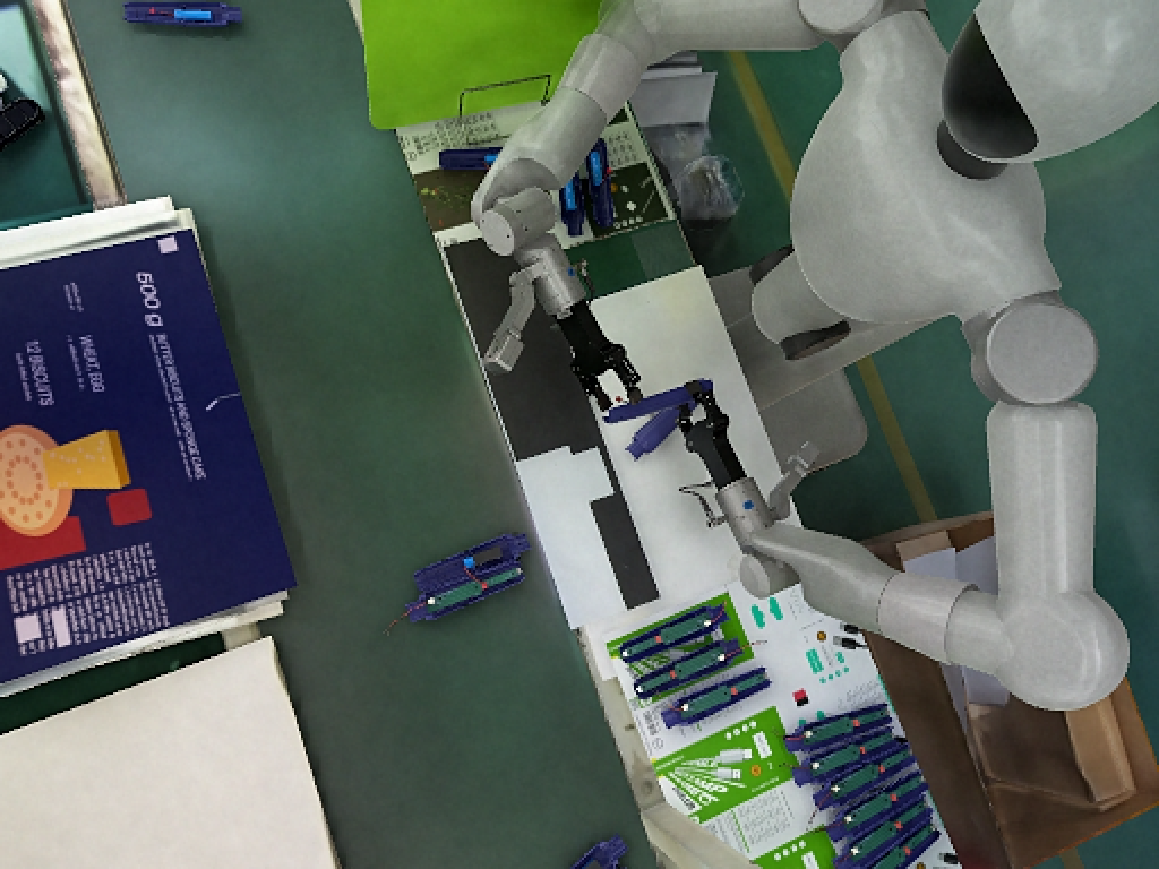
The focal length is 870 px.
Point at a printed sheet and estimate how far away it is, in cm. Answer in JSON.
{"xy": [720, 786], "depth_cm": 122.5}
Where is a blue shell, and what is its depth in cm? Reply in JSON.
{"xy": [829, 795], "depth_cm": 122.8}
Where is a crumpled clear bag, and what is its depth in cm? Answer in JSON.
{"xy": [716, 188], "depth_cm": 211.7}
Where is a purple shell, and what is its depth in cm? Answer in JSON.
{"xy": [671, 394], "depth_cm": 117.2}
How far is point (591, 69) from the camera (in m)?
1.080
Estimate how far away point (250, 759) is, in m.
1.119
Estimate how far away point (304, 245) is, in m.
1.296
